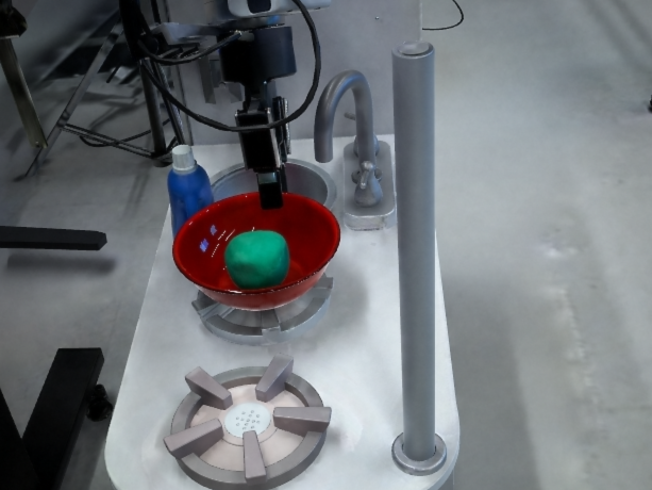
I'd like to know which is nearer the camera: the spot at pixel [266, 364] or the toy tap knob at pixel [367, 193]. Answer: spot at pixel [266, 364]
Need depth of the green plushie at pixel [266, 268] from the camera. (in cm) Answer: 85.0
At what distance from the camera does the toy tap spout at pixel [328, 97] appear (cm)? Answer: 92.6
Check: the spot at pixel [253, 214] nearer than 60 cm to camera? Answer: Nope.
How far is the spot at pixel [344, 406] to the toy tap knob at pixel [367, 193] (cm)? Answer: 27.4
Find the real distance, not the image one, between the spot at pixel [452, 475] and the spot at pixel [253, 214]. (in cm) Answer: 32.3
